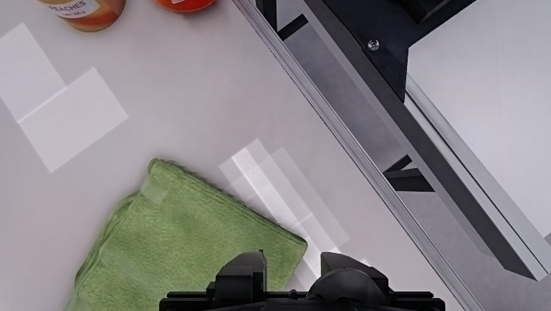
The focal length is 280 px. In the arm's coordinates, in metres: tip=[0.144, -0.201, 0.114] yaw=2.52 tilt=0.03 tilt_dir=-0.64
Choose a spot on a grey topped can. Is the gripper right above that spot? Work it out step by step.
Grey topped can: at (84, 11)
Spot straight below the gripper: (289, 244)
Error right in the picture ≈ -0.165 m
Error up in the picture ≈ 0.187 m
Picture right, in the arm's axes = (cos(yaw), sin(yaw)) = (cos(2.52), sin(2.52)) = (-0.813, 0.582)
Picture up, in the arm's axes = (-sin(yaw), cos(yaw)) = (-0.582, -0.813)
Move = error right × picture right + error up × picture up = -0.165 × (-0.813, 0.582) + 0.187 × (-0.582, -0.813) = (0.025, -0.248) m
Target = tip + move = (0.144, -0.201) + (0.025, -0.248) = (0.169, -0.449) m
Distance to move = √(0.025² + (-0.248)²) = 0.249 m
Lined up (within 0.02 m)? 0.249 ≥ 0.02, so no
